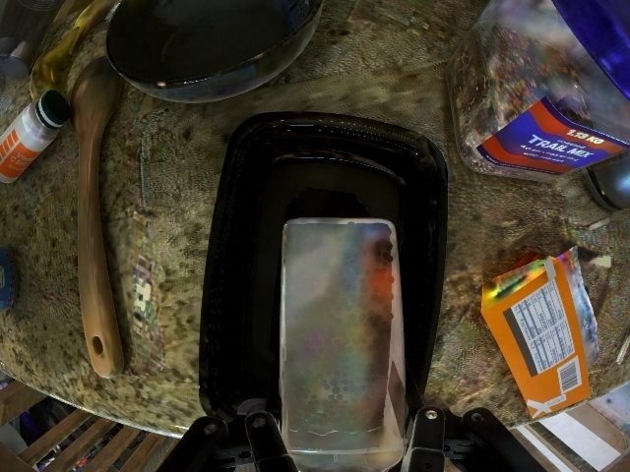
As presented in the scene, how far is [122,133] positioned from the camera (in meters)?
0.230

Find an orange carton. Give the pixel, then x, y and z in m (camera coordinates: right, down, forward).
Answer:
(523, 316), at (0.159, 0.061, 0.189)

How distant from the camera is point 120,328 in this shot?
214 millimetres

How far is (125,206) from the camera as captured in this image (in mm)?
224

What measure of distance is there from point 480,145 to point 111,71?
13.38 inches

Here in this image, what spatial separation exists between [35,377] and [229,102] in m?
0.353

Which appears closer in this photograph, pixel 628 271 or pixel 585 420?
pixel 628 271

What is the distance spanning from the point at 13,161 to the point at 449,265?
421mm

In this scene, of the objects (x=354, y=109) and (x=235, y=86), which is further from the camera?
(x=354, y=109)

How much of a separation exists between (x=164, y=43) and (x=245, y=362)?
0.296 m

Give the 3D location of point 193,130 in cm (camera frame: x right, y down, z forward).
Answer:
(-10.2, -8.9, 23.1)

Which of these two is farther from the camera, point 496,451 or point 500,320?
point 500,320

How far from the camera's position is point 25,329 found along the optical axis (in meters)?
0.210

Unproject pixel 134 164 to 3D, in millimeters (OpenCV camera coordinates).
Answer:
(-157, -62, 227)

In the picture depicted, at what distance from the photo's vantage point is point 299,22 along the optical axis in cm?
22.1

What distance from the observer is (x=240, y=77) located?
173mm

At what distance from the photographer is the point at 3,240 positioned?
218 millimetres

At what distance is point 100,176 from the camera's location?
0.742 ft
